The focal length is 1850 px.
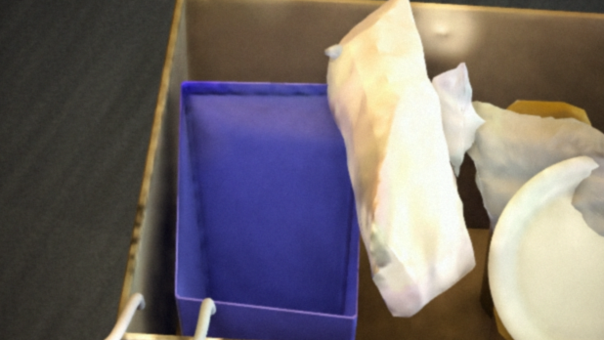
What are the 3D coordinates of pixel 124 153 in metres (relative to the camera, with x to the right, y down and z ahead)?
(-0.269, -0.024, 2.804)

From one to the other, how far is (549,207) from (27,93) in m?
1.631

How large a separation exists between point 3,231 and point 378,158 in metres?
1.443

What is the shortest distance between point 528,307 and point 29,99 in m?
1.633

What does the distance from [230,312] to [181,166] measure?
0.457 ft

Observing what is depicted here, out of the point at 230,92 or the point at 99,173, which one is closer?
the point at 230,92

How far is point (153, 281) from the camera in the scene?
4.711 ft

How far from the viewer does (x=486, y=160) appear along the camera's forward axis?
1419mm

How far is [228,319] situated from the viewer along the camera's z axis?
1.362 meters

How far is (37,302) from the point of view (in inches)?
102.38

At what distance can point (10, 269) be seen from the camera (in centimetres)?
264.2

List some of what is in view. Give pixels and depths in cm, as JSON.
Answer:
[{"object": "white plastic bag", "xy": [392, 150], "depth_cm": 134.3}]

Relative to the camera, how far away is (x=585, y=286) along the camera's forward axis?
1.388 metres

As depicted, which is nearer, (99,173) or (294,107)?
(294,107)

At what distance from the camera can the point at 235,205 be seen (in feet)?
5.096

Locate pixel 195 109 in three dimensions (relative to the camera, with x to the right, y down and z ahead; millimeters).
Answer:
(-85, -48, 1484)

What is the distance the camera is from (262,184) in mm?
1533

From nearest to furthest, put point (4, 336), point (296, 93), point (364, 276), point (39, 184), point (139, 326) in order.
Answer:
point (139, 326) < point (296, 93) < point (364, 276) < point (4, 336) < point (39, 184)
